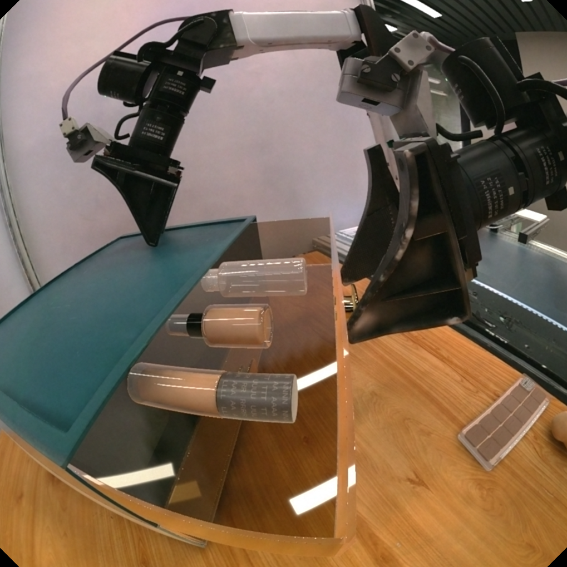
Of the beige foundation bottle @ (x=242, y=328) and the beige concealer tube @ (x=194, y=395), the more distant from the viewpoint is the beige foundation bottle.
The camera's distance to the clear bottle @ (x=271, y=280) comes out to 0.27 meters.
Along the optical axis, the surface at (x=164, y=65) lies beyond the brown eyeshadow palette @ (x=481, y=442) by 0.04 meters.
Straight-line distance, the clear bottle @ (x=271, y=280) to the beige foundation bottle @ (x=242, y=328): 0.08 meters.
Of the surface at (x=426, y=325) and the surface at (x=109, y=94), the camera is closer to the surface at (x=426, y=325).
The range from the camera to the surface at (x=134, y=36) is 0.23 meters.
Relative to the camera, the surface at (x=63, y=78) sits at a depth of 0.31 meters.
The camera's distance to the surface at (x=535, y=127) comes out to 0.10 meters.
